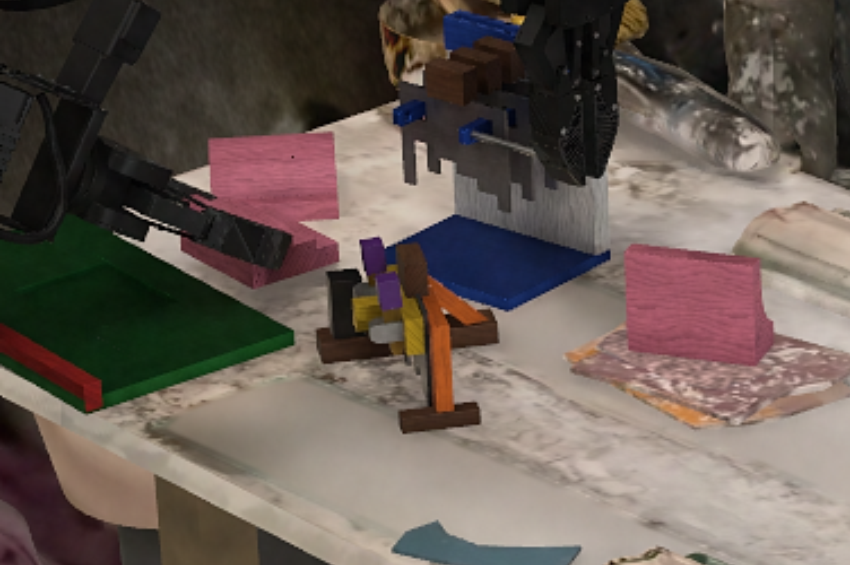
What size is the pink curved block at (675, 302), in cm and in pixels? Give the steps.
Physical size: about 9.4 cm
Opposite edges: (626, 296), (765, 313)
Apparent size = sqrt((765 - 626)^2 + (313 - 296)^2) = 140 px
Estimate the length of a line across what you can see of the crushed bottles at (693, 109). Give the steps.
Physical size: about 5.0 cm
Opposite edges: (675, 144), (707, 84)
Apparent size = sqrt((707 - 675)^2 + (144 - 84)^2) = 68 px
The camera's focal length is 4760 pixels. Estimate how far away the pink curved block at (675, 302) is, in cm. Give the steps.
Depth = focal length * physical size / apparent size = 4760 * 9.4 / 140 = 319.6 cm
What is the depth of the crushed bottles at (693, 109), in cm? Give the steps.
Depth = focal length * physical size / apparent size = 4760 * 5.0 / 68 = 350.0 cm
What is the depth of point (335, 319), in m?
3.17
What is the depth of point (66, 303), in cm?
326.2
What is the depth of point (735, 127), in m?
3.43
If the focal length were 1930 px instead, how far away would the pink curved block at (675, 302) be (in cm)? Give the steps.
Depth = focal length * physical size / apparent size = 1930 * 9.4 / 140 = 129.6 cm
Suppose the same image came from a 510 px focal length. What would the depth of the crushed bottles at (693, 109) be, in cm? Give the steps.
Depth = focal length * physical size / apparent size = 510 * 5.0 / 68 = 37.5 cm
